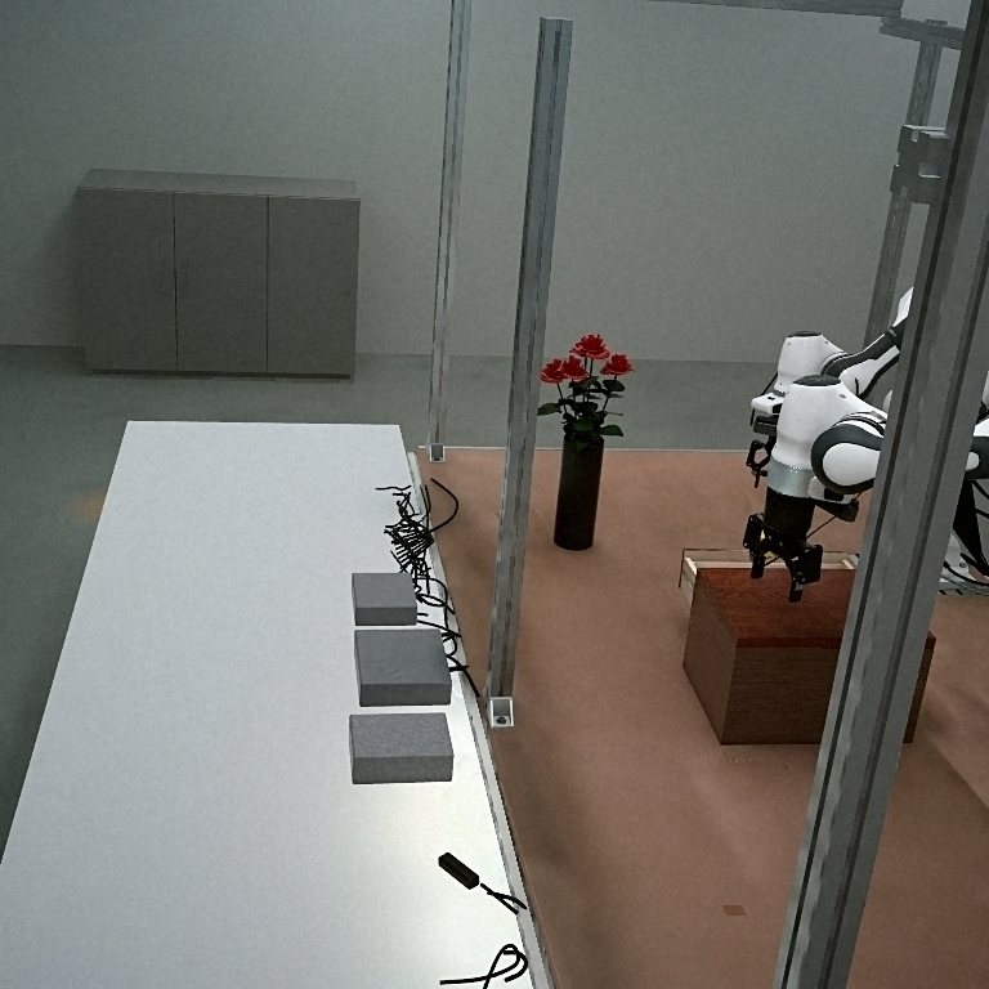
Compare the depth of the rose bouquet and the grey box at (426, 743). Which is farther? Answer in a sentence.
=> That would be the rose bouquet.
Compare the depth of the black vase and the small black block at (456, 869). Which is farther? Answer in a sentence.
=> That would be the black vase.
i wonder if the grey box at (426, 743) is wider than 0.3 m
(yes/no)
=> no
